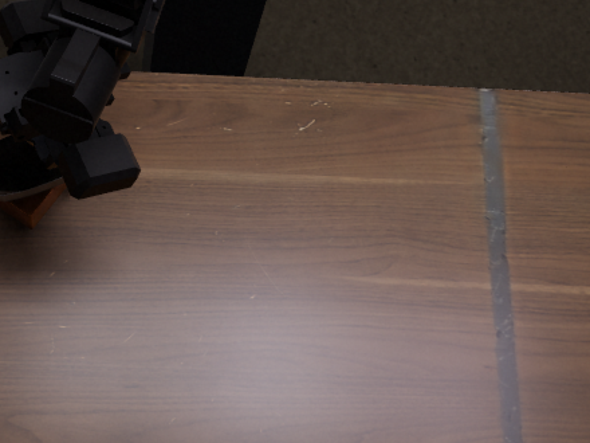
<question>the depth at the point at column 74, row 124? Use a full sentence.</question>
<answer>Looking through the camera, the point at column 74, row 124 is about 80.6 cm away.</answer>
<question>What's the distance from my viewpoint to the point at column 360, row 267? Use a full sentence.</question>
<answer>In camera coordinates, the point at column 360, row 267 has a depth of 112.7 cm.</answer>
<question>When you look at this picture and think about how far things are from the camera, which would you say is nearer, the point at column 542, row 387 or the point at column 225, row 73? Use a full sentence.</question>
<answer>Comparing the point at column 542, row 387 and the point at column 225, row 73, the smaller distance from the camera belongs to the point at column 542, row 387.</answer>
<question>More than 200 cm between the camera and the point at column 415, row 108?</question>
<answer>Nope.</answer>
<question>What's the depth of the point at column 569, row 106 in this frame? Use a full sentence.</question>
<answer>The estimated depth of the point at column 569, row 106 from the camera is 123.3 cm.</answer>
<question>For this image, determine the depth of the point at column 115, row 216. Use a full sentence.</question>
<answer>Looking through the camera, the point at column 115, row 216 is about 109.8 cm away.</answer>
